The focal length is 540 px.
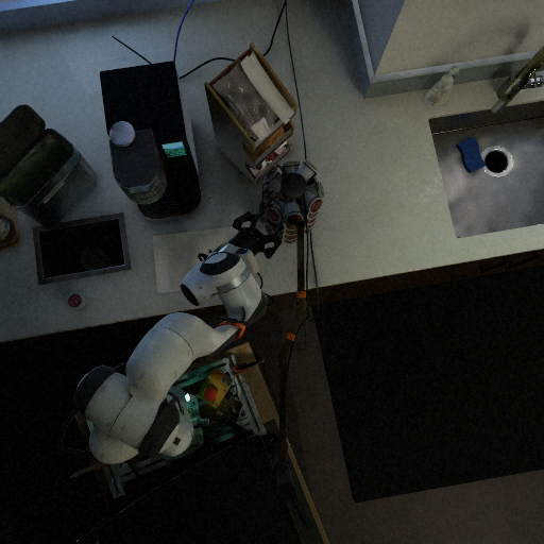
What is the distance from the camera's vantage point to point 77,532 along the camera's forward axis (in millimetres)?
2380

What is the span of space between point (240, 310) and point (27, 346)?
1.176m

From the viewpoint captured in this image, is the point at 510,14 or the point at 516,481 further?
the point at 516,481

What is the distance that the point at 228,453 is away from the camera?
5.133 ft

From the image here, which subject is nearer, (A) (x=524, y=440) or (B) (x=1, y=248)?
(B) (x=1, y=248)

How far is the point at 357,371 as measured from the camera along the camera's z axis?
251.5 centimetres

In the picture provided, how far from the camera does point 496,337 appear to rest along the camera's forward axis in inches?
100.54

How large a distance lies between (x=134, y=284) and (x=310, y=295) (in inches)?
26.91

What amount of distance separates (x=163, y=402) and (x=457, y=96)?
4.613ft

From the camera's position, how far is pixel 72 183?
162.9cm

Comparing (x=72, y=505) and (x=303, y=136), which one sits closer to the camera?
(x=303, y=136)

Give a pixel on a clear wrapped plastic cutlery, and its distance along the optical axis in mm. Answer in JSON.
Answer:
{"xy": [256, 106], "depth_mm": 1447}

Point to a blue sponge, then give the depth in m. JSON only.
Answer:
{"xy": [471, 154], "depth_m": 1.950}

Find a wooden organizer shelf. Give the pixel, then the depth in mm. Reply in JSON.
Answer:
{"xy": [223, 128], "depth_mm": 1541}

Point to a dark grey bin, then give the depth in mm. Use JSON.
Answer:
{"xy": [22, 168], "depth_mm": 1572}

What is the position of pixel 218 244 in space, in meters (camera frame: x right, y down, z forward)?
(-0.169, -0.085, 1.715)

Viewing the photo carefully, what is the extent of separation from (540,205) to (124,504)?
68.17 inches

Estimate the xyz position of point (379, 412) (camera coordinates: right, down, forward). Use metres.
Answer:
(0.492, 0.643, 2.487)

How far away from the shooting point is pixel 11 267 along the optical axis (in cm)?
169.7

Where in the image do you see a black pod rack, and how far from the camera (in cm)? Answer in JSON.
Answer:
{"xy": [288, 184], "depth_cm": 140.0}

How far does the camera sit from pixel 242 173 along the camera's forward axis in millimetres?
1761

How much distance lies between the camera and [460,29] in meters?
1.538
